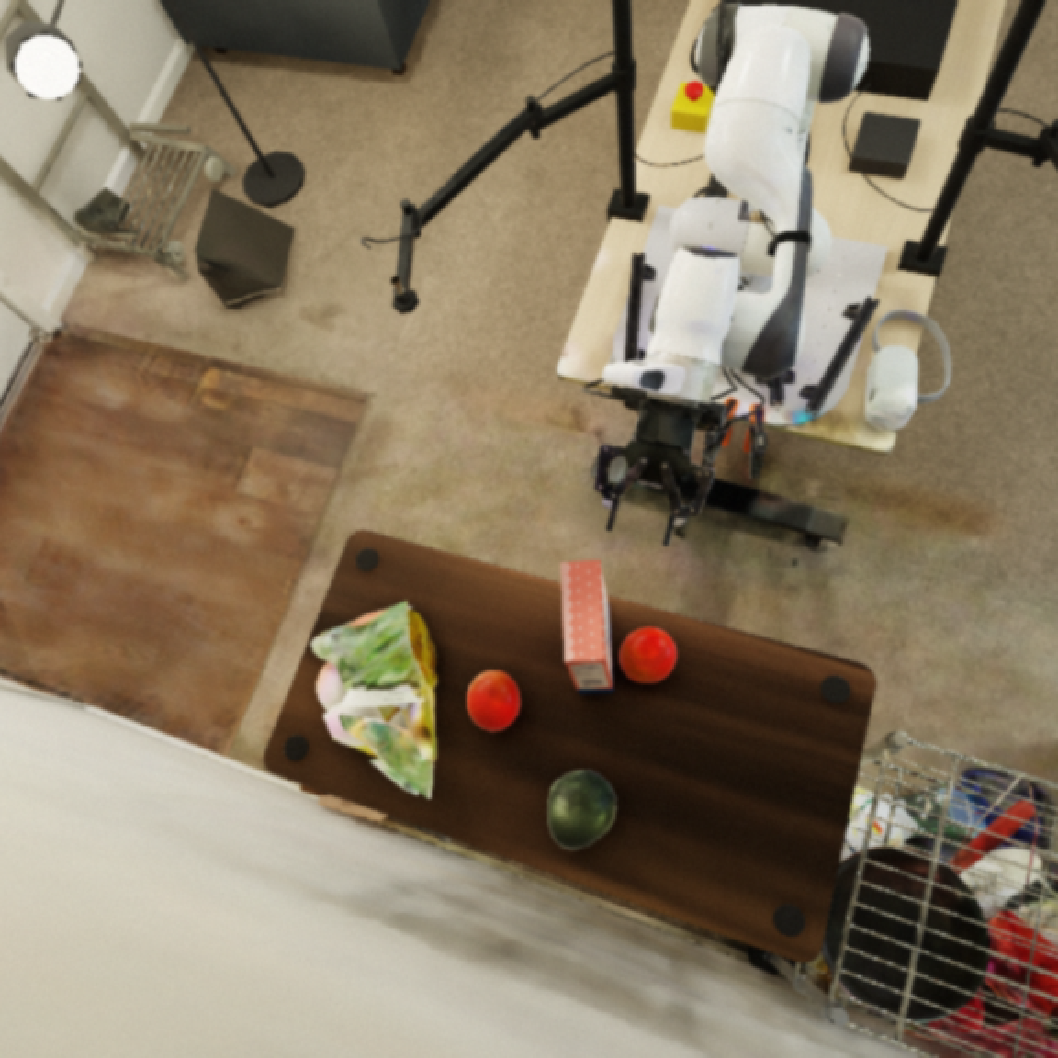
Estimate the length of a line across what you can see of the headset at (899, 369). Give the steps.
Actual span ≈ 15.6 cm
Edges: (869, 367), (951, 374)
Span in pixels = √((951 − 869)² + (374 − 367)²) = 82 px
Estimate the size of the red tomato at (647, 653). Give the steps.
Actual span ≈ 5.7 cm
Edges: (647, 626), (647, 682)
Span in pixels = 682 − 626 = 56 px
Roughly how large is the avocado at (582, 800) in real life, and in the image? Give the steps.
Actual span ≈ 7.3 cm
Edges: (582, 770), (582, 848)
Span in pixels = 848 − 770 = 78 px
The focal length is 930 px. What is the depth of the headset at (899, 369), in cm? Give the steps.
Distance from the camera = focal length × actual span / span in pixels = 930 × 15.6 / 82 = 176.9 cm
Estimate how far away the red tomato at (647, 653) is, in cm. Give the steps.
Distance from the camera = focal length × actual span / span in pixels = 930 × 5.7 / 56 = 94.7 cm
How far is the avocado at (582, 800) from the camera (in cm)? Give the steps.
Distance from the camera = focal length × actual span / span in pixels = 930 × 7.3 / 78 = 87.0 cm
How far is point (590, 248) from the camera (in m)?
2.827
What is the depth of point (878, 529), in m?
2.384
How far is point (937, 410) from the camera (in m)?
2.453
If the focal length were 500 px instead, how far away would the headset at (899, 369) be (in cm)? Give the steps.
Distance from the camera = focal length × actual span / span in pixels = 500 × 15.6 / 82 = 95.1 cm
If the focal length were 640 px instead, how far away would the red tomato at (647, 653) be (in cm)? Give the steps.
Distance from the camera = focal length × actual span / span in pixels = 640 × 5.7 / 56 = 65.1 cm
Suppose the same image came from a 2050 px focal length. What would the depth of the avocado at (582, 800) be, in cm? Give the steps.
Distance from the camera = focal length × actual span / span in pixels = 2050 × 7.3 / 78 = 191.9 cm
